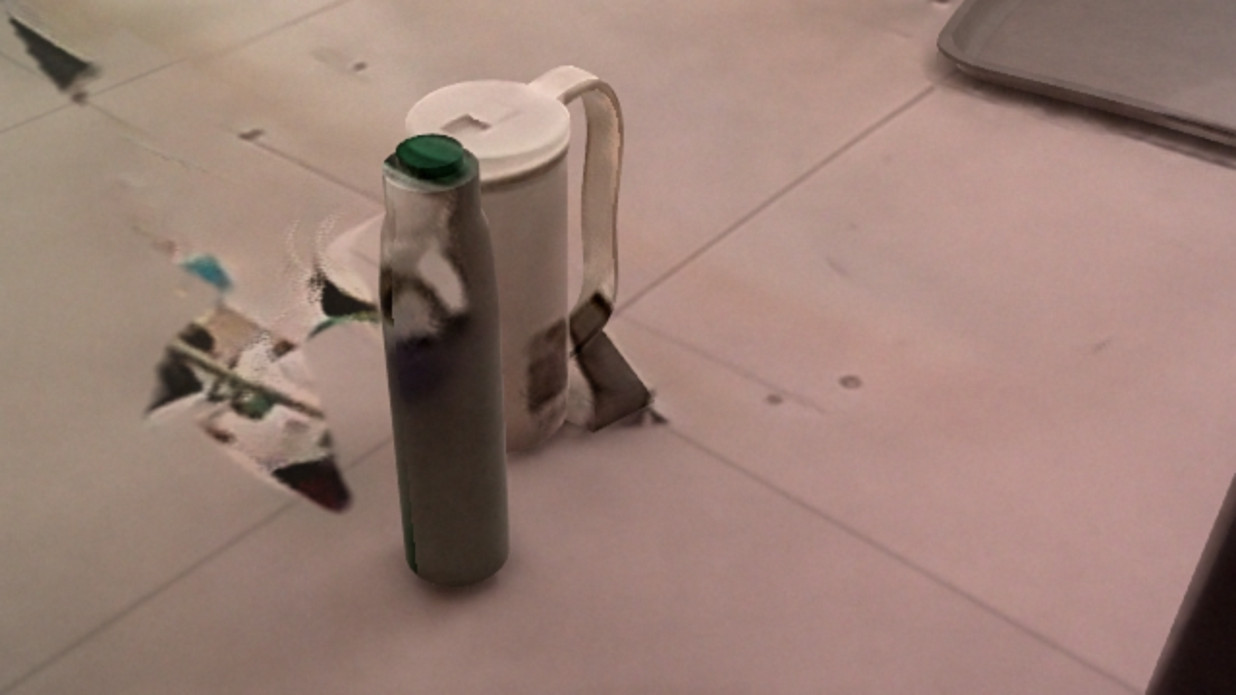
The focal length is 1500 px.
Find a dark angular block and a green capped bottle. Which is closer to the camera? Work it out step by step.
Dark angular block: at (613, 379), depth ≈ 108.4 cm
Green capped bottle: at (439, 315), depth ≈ 81.8 cm
Depths: 81.8 < 108.4
Closer to the camera: green capped bottle
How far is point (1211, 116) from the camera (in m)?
1.456
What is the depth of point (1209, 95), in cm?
149.1
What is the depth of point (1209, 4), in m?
1.663
